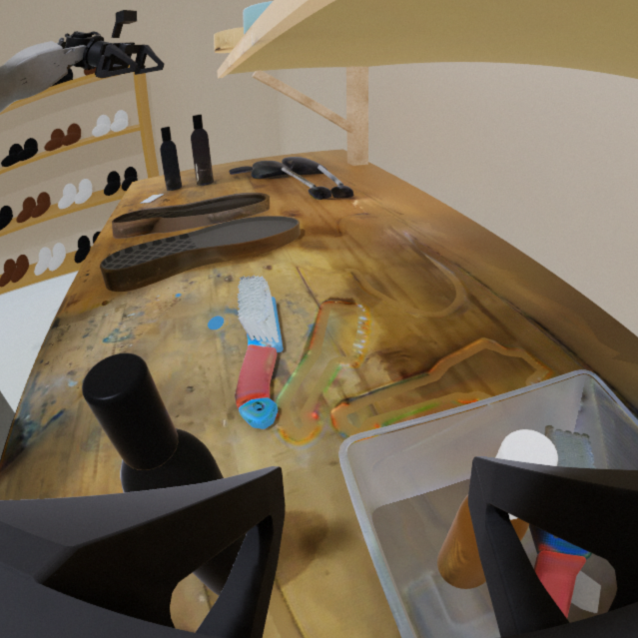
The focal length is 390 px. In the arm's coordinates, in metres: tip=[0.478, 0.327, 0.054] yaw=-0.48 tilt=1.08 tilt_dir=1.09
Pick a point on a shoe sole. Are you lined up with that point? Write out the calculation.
Shoe sole: at (123, 273)
Spot straight below the gripper: (367, 603)
Offset right in the picture ~ -0.286 m
Offset up in the picture ~ 0.310 m
Picture right, in the arm's axes = (cos(yaw), sin(yaw)) = (cos(-0.48), sin(-0.48)) = (0.887, -0.462)
Picture up, in the arm's axes = (-sin(yaw), cos(yaw)) = (0.462, 0.887)
Move = offset right * picture right + offset up * picture up = -0.286 * (0.887, -0.462) + 0.310 * (0.462, 0.887) = (-0.110, 0.407) m
Goal = tip + move = (0.478, 0.327) + (-0.110, 0.407) = (0.368, 0.734) m
Distance to move = sqrt((-0.110)**2 + 0.407**2) = 0.422 m
Lined up (within 0.02 m)? 0.422 >= 0.02, so no
